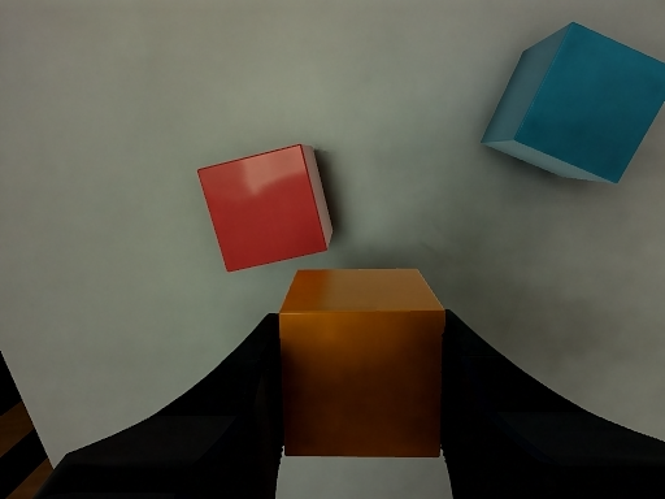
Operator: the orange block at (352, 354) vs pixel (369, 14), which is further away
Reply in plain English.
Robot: Farther: pixel (369, 14)
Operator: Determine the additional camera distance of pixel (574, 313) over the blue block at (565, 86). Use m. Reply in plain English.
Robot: Just about 0.059 m.
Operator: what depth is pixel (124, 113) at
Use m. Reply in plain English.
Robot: The camera is 0.187 m from pixel (124, 113).
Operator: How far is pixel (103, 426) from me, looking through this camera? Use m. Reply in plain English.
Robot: Approximately 0.226 m.
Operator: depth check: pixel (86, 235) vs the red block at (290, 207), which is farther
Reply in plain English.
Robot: Pixel (86, 235) is deeper.
